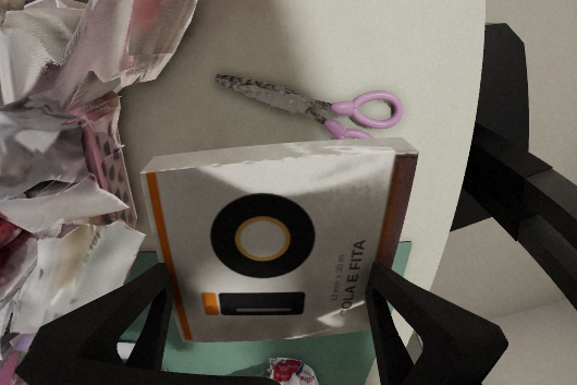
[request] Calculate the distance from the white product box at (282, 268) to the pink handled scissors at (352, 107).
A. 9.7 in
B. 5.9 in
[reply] B. 5.9 in
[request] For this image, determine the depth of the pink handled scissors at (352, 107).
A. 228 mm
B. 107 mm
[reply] A. 228 mm
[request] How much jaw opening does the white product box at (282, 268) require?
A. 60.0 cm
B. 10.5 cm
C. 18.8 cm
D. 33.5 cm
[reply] B. 10.5 cm
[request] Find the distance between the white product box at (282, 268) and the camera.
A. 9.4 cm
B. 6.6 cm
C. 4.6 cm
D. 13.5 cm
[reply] D. 13.5 cm
